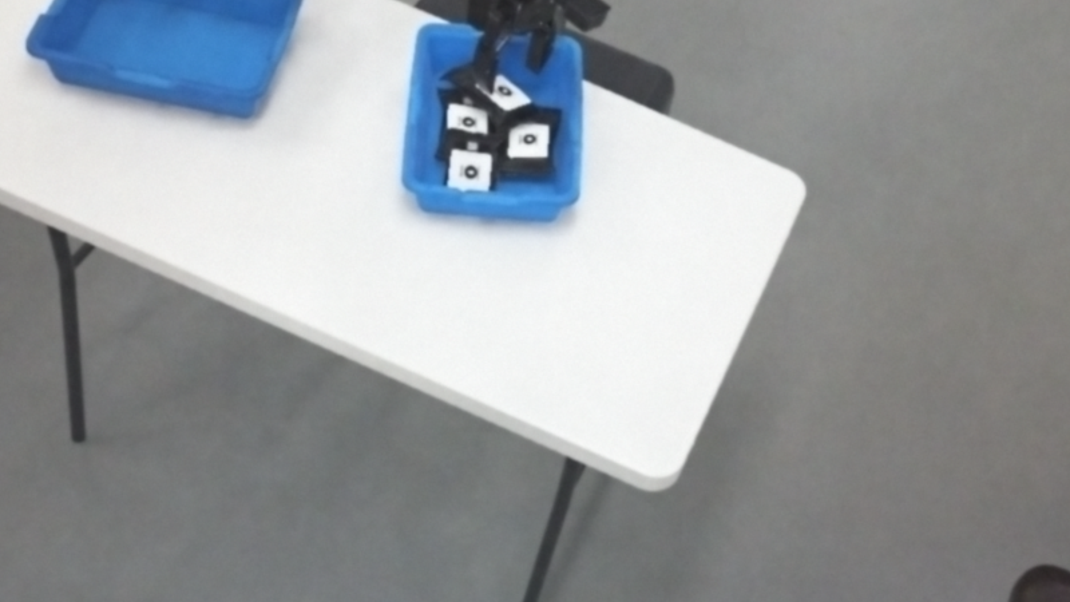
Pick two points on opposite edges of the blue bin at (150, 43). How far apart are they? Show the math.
Real size ≈ 32.1 cm
Edges: (49, 6), (283, 53)
Size in pixels = sqrt((283 - 49)^2 + (53 - 6)^2) = 239 px
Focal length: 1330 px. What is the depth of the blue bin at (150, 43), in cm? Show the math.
Depth = focal length * real size / size in pixels = 1330 * 32.1 / 239 = 178.6 cm
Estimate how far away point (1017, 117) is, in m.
3.31
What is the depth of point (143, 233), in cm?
171.9
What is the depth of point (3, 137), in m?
1.77
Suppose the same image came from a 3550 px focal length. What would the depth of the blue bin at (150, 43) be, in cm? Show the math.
Depth = focal length * real size / size in pixels = 3550 * 32.1 / 239 = 476.8 cm
